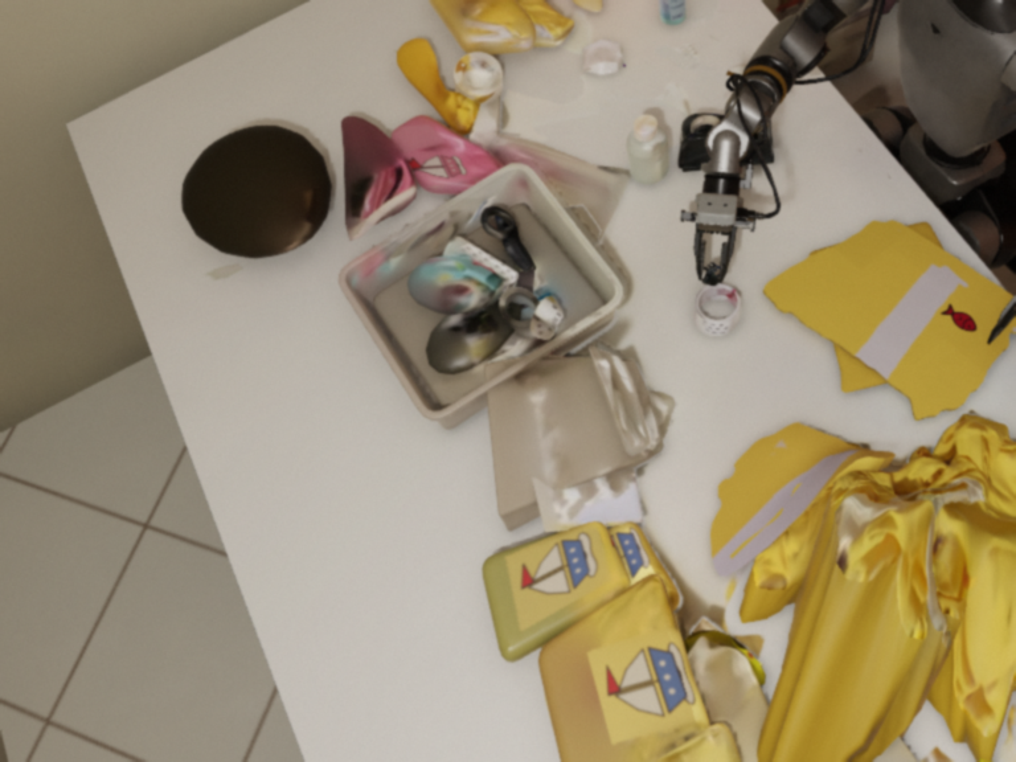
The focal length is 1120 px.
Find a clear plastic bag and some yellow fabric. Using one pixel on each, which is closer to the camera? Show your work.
Clear plastic bag: at (594, 185), depth ≈ 171.0 cm
Yellow fabric: at (876, 311), depth ≈ 152.4 cm
Comparison: 152.4 < 171.0
Answer: yellow fabric
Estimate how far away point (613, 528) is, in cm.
145.4
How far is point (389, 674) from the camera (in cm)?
145.6
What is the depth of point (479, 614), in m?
1.467
